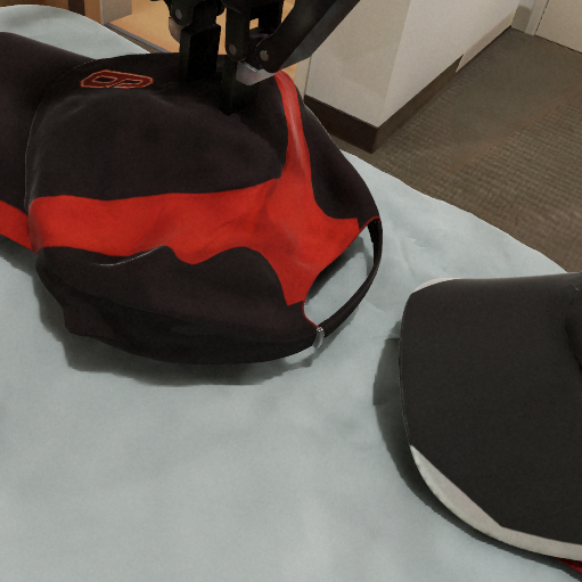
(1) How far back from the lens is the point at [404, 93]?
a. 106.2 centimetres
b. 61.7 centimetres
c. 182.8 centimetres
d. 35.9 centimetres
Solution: c
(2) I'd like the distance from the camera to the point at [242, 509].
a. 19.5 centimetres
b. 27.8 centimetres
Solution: b
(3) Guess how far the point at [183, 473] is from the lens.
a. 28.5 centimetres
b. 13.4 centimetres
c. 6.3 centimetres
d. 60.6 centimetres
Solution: a
